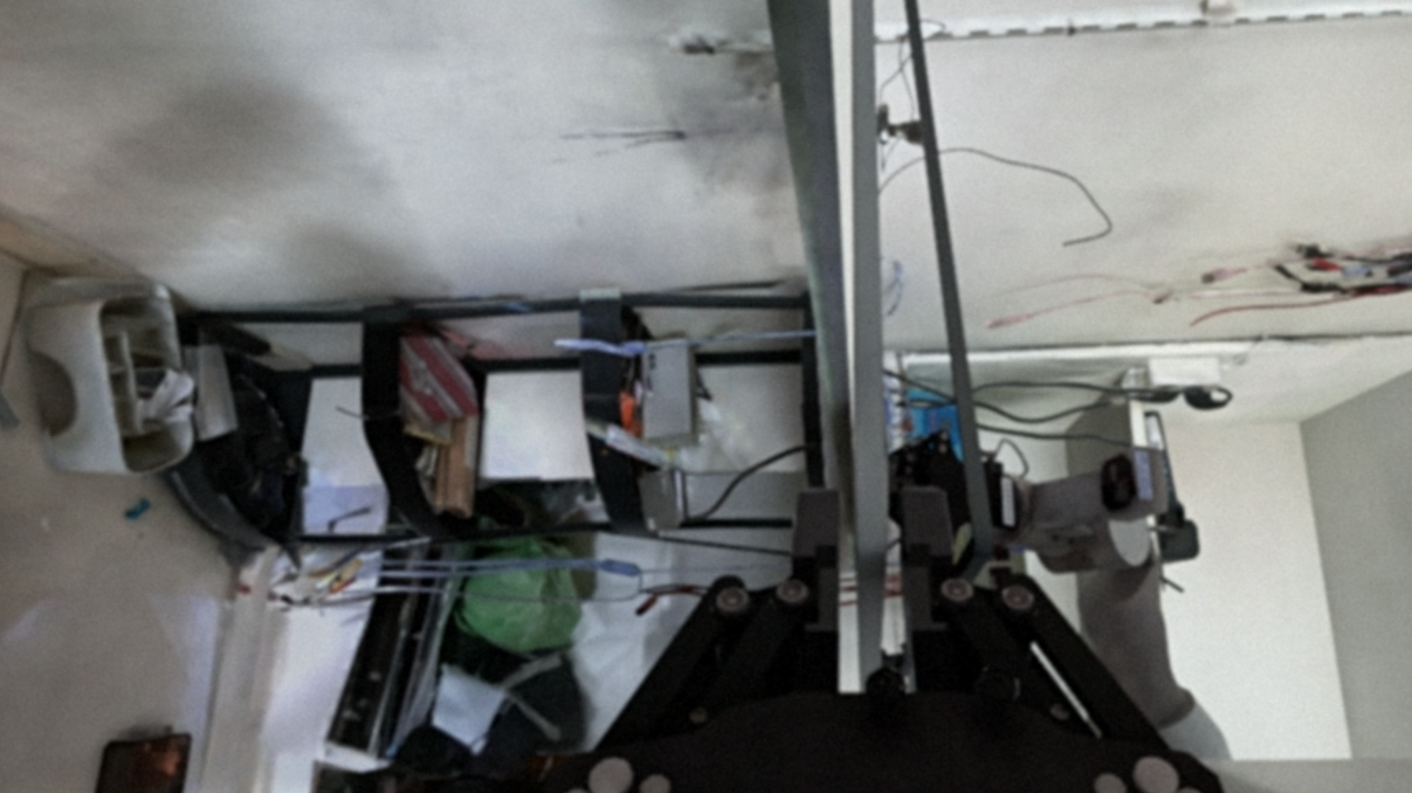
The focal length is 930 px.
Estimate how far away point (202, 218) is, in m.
0.907
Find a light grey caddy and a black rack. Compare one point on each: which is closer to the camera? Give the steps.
Light grey caddy: at (111, 432), depth ≈ 98.9 cm
Black rack: at (409, 488), depth ≈ 115.9 cm
Comparison: 98.9 < 115.9
Closer: light grey caddy
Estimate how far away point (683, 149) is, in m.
0.807
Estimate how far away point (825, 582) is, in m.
0.158
